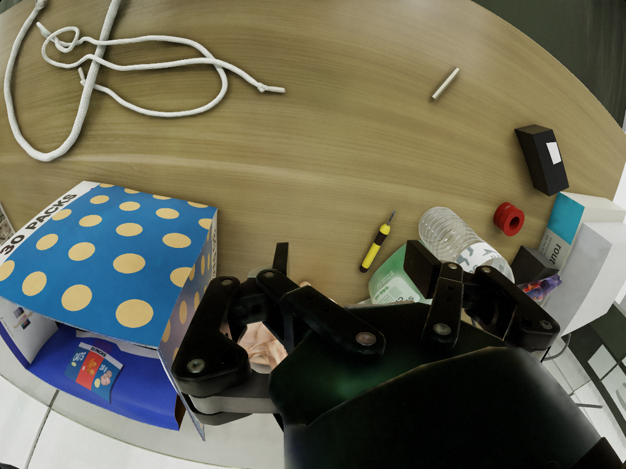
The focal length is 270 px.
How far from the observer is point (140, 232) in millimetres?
228

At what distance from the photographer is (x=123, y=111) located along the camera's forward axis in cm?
25.9

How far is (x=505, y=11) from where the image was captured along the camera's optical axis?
2.068 ft

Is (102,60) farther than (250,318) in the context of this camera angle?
Yes

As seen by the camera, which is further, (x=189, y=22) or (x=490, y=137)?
(x=490, y=137)

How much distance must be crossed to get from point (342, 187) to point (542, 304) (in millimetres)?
483

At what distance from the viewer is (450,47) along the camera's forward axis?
248 millimetres

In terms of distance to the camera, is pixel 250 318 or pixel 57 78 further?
pixel 57 78

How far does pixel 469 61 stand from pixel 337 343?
0.370 m

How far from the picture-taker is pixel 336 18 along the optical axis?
232 mm

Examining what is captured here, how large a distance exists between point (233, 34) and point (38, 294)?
315mm

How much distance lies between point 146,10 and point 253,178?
268mm

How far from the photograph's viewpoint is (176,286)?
184 mm

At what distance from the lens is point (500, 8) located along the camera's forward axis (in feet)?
2.051

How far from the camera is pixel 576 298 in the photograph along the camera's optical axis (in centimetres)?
31.4

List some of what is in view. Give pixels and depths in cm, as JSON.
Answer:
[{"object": "yellow screwdriver", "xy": [376, 246], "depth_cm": 36.6}, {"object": "thick white rope", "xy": [95, 67], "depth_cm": 20.9}, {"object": "black box", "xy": [543, 171], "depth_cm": 29.3}, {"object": "red hollow cylinder", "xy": [507, 218], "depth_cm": 33.9}, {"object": "thin white rope", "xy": [233, 68], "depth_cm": 24.7}]

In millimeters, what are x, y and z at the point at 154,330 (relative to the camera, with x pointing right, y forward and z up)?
(-100, 143, -61)

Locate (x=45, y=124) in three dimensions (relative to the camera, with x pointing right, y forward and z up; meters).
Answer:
(-0.410, 0.240, 0.168)
